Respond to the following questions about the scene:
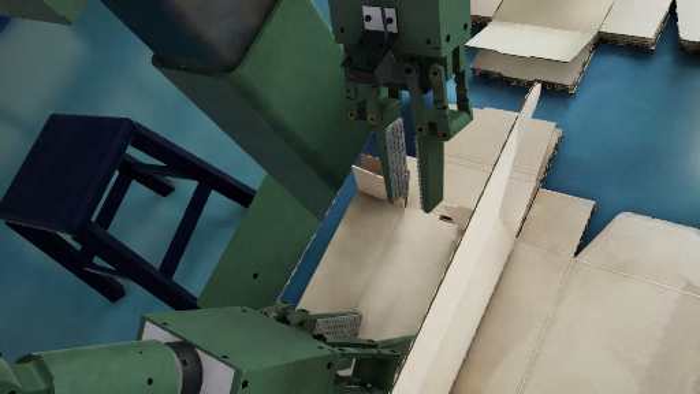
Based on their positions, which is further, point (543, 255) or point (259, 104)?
point (259, 104)

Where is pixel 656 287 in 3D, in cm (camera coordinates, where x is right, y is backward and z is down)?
(23.4, -50.7, 6.9)

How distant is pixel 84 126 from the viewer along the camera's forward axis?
148.1 centimetres

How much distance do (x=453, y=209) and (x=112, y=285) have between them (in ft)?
4.690

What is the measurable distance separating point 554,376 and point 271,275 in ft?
2.581

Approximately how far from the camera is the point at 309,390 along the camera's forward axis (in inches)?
16.57

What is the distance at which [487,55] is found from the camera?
68.4cm

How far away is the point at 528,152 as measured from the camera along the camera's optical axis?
595 millimetres

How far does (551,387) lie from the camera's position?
50.6 cm

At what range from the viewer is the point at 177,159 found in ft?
5.066

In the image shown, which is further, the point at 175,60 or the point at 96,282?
the point at 96,282

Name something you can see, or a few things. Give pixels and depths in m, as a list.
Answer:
- stool (43, 179): 1.453 m

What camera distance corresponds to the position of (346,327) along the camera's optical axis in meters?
0.571

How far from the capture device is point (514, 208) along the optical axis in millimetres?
583

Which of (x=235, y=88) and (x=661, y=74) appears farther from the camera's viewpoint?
(x=235, y=88)

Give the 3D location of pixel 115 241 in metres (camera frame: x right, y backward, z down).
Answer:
(-0.506, -1.437, 0.096)

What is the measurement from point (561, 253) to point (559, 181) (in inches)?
3.05

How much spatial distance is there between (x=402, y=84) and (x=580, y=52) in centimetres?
24.9
